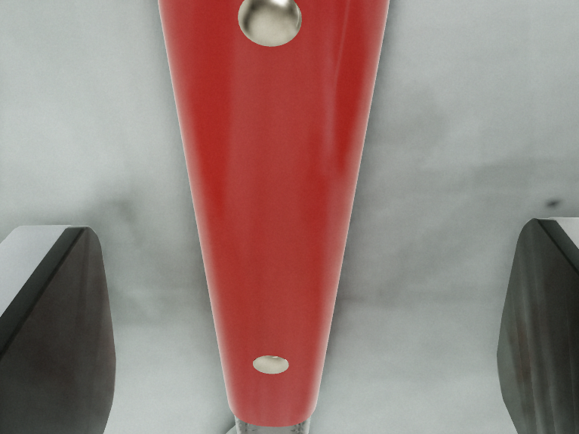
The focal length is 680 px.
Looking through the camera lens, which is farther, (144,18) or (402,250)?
(402,250)

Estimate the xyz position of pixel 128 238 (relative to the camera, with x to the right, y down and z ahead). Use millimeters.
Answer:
(-20, 3, 85)

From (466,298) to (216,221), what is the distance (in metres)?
0.044

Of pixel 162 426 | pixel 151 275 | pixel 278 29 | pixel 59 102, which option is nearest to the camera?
pixel 278 29

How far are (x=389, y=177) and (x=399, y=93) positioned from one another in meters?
0.012

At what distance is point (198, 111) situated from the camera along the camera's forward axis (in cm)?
5.7

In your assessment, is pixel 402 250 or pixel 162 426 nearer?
pixel 402 250

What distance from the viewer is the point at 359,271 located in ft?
0.295

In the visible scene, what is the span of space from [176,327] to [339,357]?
26mm

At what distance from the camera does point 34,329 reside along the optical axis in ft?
0.165

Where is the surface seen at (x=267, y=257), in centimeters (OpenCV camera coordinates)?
(-0.2, 0.4, 7.0)

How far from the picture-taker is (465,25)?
6.3 centimetres

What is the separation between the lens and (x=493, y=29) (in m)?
0.063

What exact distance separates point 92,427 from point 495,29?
53 mm

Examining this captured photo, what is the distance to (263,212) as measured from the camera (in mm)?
64

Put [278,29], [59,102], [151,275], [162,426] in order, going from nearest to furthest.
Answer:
[278,29], [59,102], [151,275], [162,426]

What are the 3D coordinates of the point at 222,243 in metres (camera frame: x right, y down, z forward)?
(-0.007, 0.003, 0.069)

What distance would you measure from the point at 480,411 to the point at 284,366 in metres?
0.050

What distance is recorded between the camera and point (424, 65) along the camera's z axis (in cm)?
6.6

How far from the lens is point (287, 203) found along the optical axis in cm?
6.3

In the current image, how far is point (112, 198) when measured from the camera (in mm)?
79

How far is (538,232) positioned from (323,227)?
20 mm
